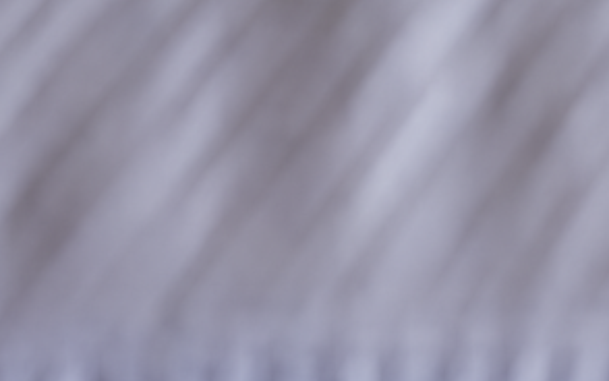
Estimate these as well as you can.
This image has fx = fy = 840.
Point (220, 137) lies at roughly 10.0 cm from the camera.
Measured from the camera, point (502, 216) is 9.7 cm away.
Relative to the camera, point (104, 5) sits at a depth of 10.6 cm.
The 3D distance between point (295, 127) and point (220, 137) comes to 0.9 cm.
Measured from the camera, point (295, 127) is 9.9 cm away.
